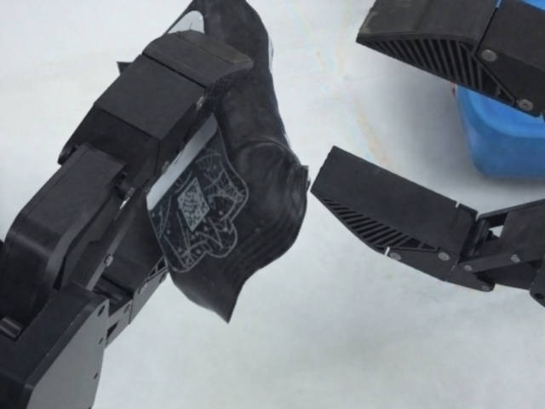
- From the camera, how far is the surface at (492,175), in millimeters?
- 729 millimetres
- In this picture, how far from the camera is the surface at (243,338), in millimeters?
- 649 millimetres
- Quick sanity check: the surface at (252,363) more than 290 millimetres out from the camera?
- yes
